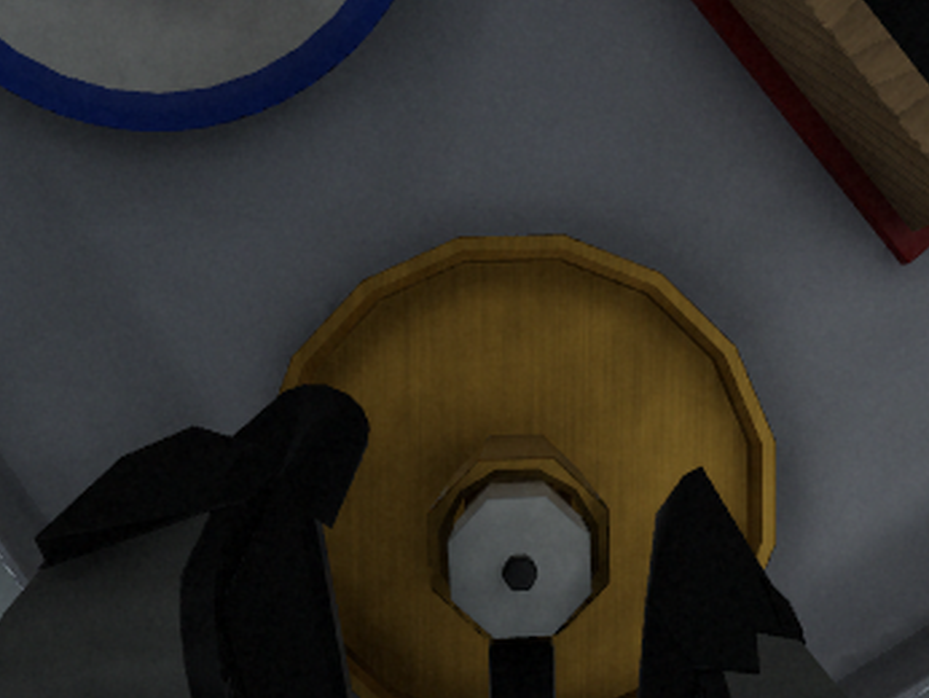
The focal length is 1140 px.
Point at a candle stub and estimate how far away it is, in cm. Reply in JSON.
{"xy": [519, 562], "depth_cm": 12.3}
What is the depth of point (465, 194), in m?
0.210
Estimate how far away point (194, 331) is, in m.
0.212
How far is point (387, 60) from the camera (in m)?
0.207
